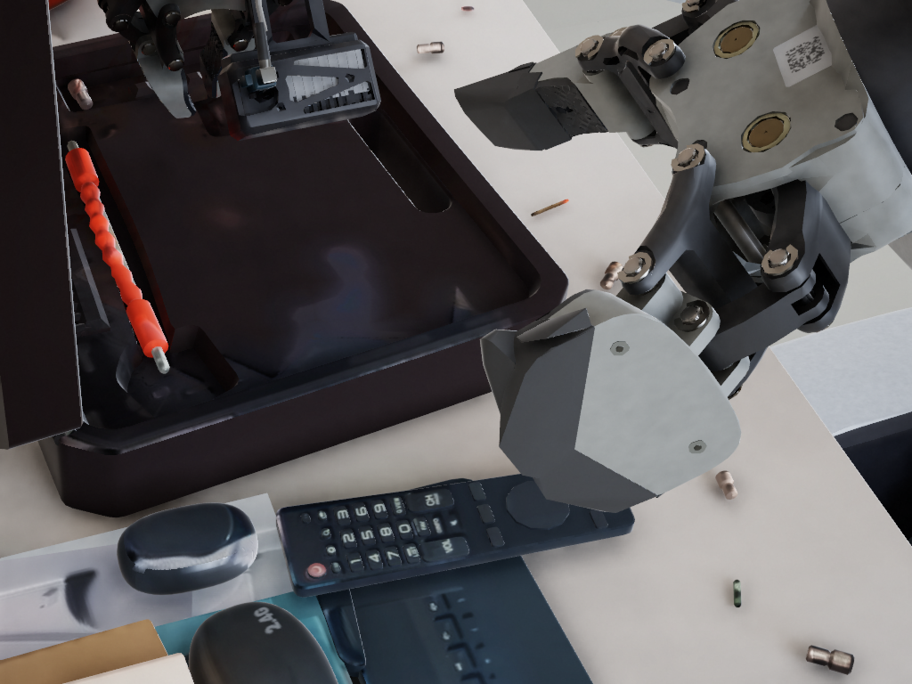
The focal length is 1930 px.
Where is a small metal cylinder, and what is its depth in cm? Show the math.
Pixel: (813, 656)
Opposite edges: (806, 652), (853, 665)
Size in pixels = sqrt((853 - 806)**2 + (665 - 652)**2) = 49 px
Physical size ~ 2.1 cm
Depth = focal length * physical size / size in pixels = 1930 * 2.1 / 49 = 82.7 cm
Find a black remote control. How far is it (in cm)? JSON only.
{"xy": [330, 564], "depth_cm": 85.4}
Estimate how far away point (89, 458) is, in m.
0.865
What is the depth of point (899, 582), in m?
0.902
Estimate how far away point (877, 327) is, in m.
1.642
